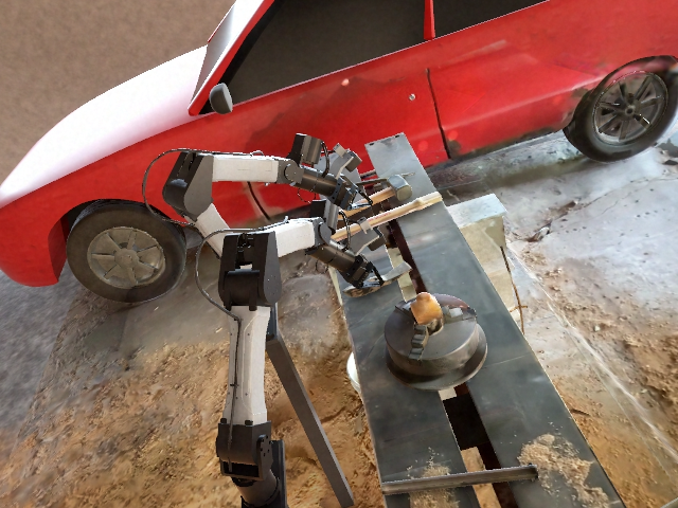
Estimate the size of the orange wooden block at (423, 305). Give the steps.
True size ~ 5.8 cm
Opposite edges: (418, 294), (432, 321)
Apparent size = sqrt((432 - 418)**2 + (321 - 294)**2) = 30 px
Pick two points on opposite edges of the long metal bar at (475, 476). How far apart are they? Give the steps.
True size ~ 24.7 cm
Opposite edges: (381, 486), (537, 471)
Apparent size = sqrt((537 - 381)**2 + (486 - 471)**2) = 157 px
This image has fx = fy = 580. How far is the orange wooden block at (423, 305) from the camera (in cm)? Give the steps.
Distance from the camera = focal length * true size / apparent size = 580 * 5.8 / 30 = 112.1 cm
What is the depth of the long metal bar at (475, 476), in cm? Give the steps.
Distance from the camera = focal length * true size / apparent size = 580 * 24.7 / 157 = 91.2 cm
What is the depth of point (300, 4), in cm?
251.6
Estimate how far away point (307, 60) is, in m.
2.59
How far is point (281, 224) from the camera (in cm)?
110.4
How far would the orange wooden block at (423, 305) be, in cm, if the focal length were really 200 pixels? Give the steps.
Distance from the camera = focal length * true size / apparent size = 200 * 5.8 / 30 = 38.7 cm
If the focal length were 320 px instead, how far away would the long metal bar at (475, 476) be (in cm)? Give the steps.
Distance from the camera = focal length * true size / apparent size = 320 * 24.7 / 157 = 50.3 cm
